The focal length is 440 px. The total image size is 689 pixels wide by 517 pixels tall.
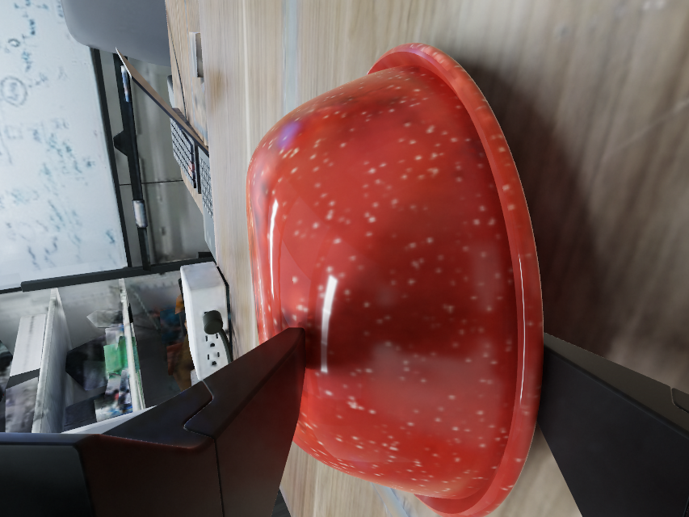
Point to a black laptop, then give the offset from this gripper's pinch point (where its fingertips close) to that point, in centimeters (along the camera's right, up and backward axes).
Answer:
(207, 191), offset (-27.9, 15.1, -74.5)

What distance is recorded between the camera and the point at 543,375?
0.092 m

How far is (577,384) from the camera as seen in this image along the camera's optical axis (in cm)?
8.0

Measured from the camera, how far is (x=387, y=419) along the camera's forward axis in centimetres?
10.6

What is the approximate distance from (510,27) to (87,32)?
1681 millimetres

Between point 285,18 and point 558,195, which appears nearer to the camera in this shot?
point 558,195

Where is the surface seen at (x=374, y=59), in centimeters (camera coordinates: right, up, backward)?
(1.3, 8.8, -19.2)

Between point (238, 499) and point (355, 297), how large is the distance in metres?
0.048

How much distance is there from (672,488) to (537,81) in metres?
0.103

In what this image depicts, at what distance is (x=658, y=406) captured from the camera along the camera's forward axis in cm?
6.4

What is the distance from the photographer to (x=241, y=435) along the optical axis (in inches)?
2.57

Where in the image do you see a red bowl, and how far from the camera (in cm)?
(447, 408), 10.2 cm

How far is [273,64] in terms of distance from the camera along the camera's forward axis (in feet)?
0.988

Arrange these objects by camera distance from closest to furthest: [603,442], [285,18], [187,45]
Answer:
[603,442] < [285,18] < [187,45]

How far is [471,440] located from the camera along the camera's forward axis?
10.5cm

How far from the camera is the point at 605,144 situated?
4.22 inches

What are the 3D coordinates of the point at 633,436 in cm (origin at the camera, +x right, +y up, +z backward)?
(4.5, -2.8, -6.6)

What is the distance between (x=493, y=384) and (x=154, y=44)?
5.582 ft

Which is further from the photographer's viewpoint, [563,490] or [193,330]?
[193,330]
